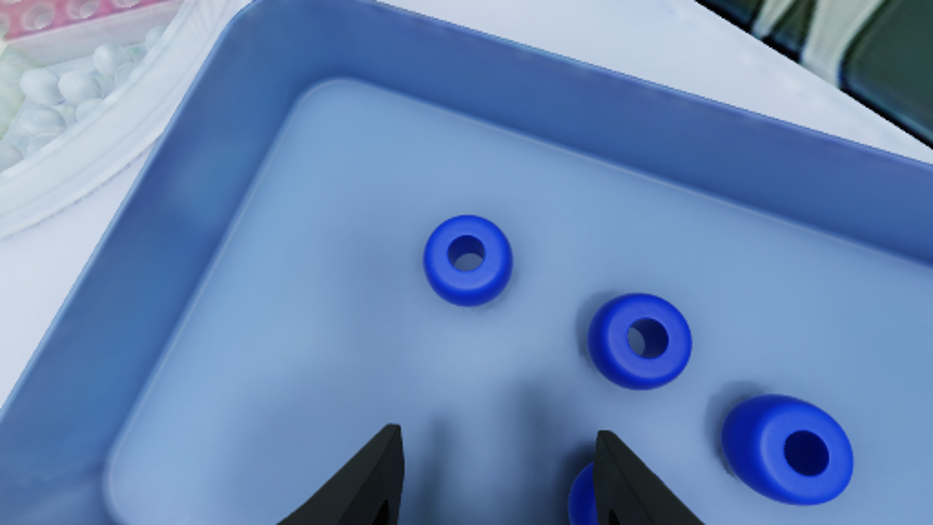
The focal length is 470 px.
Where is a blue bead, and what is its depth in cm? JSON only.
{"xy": [758, 443], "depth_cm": 12.1}
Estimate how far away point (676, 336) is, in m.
0.128
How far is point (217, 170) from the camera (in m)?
0.155
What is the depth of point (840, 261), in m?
0.152
